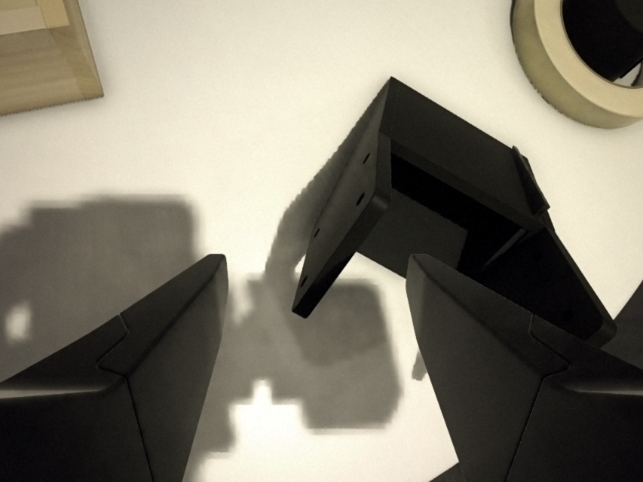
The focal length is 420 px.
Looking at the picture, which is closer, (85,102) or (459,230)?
(85,102)

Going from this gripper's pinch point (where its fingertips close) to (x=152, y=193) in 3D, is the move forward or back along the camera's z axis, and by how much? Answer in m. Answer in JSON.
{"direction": "forward", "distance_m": 0.085}

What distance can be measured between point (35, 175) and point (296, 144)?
121 millimetres

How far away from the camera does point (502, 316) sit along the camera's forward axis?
7.4cm

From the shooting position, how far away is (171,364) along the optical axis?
2.72 inches

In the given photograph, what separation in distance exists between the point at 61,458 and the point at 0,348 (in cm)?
16.5

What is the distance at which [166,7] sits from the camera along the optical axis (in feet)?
0.683

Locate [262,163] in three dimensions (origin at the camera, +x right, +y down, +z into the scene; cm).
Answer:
(-2.9, -3.9, 20.9)

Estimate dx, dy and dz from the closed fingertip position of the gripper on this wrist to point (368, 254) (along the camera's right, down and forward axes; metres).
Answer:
(0.024, -0.001, 0.104)

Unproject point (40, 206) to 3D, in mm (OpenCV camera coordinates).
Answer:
(-123, -15, 180)

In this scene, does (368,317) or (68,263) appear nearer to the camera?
(68,263)

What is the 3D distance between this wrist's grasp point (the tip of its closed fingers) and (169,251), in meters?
0.108

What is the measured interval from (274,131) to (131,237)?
8.6 cm

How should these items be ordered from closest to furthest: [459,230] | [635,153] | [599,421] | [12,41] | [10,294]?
[599,421] < [12,41] < [10,294] < [459,230] < [635,153]

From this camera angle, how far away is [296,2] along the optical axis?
227 mm

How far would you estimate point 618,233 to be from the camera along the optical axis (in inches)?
10.13

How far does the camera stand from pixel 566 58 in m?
0.244

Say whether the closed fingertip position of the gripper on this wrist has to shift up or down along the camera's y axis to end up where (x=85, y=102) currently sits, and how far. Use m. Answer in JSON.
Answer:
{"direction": "up", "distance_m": 0.072}

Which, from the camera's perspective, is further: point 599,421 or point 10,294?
point 10,294

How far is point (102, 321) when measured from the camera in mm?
179

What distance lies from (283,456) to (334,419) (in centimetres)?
2.8

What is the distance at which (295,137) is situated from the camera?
8.47 inches

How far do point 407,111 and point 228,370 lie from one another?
0.148 metres

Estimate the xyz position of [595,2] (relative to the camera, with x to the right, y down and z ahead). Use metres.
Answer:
(0.150, -0.131, 0.241)

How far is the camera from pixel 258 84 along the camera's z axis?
0.214 m

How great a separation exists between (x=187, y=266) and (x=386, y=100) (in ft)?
0.400

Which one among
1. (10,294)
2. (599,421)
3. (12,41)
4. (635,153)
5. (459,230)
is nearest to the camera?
(599,421)
